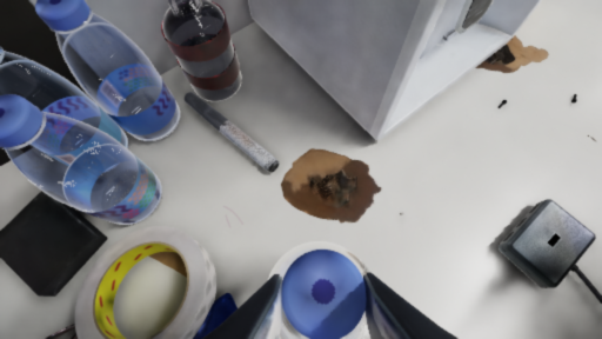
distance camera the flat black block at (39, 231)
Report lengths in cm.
30 cm
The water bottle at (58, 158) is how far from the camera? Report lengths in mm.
207 mm
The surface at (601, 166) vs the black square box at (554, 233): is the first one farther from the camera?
Yes
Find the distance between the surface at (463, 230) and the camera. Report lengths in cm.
31 cm
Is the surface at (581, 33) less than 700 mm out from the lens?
Yes
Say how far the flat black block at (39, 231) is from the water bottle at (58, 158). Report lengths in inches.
6 in
